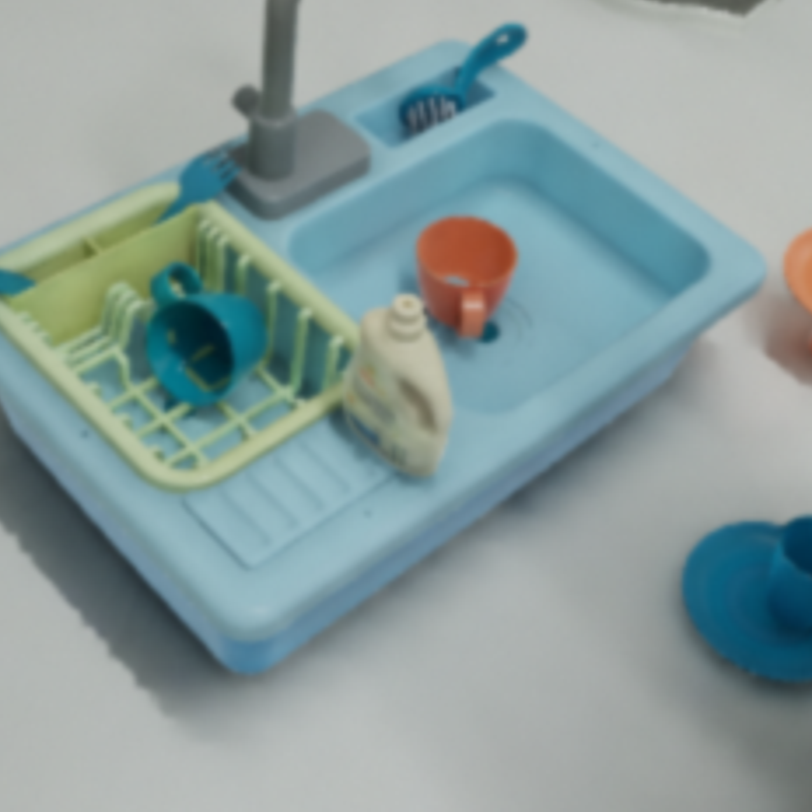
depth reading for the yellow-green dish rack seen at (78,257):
0.832 m
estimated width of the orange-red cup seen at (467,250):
0.054 m
